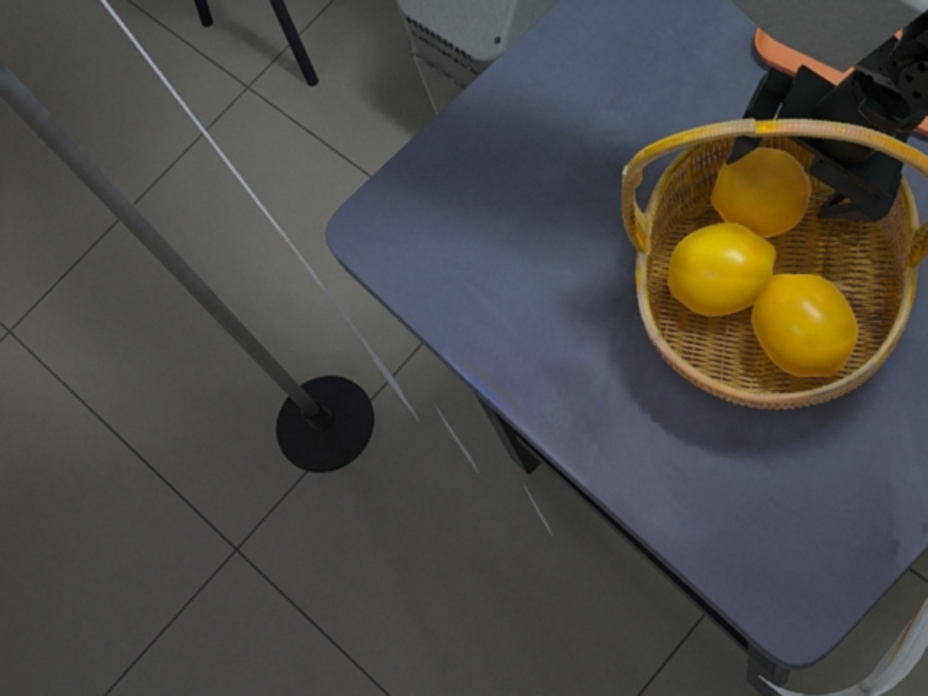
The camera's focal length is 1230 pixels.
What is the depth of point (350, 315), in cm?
200.3
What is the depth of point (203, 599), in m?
1.87
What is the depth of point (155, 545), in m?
1.92
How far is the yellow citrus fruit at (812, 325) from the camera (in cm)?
95.8
